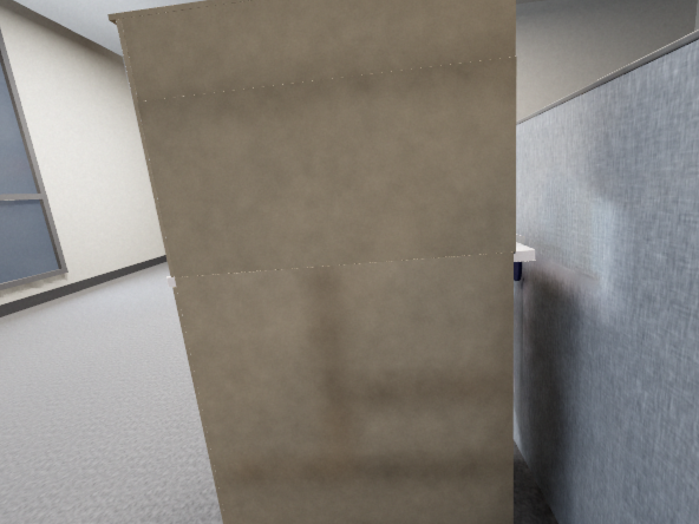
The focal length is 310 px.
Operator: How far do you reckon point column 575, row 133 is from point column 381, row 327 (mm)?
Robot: 468 millimetres
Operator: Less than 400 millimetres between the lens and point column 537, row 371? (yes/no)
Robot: no
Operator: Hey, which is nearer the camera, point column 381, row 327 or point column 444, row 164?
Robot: point column 444, row 164
